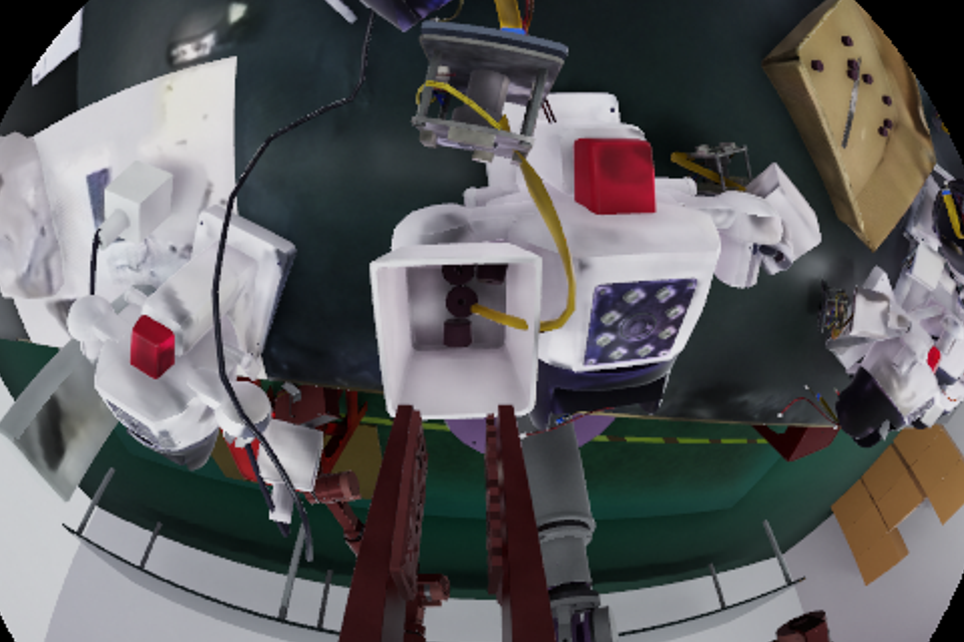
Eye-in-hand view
Horizontally speaking, is the point at (300,434) right of the tool tip?

no

Please find the distance between the point at (679,131) and the gripper's fingertips. Give it in centimeters.

around 31.4 centimetres

Is the target, the point at (310,187), left or right of where the fingers are?

left

20 centimetres forward along the gripper axis — would that still leave it short of the point at (300,434)?

no

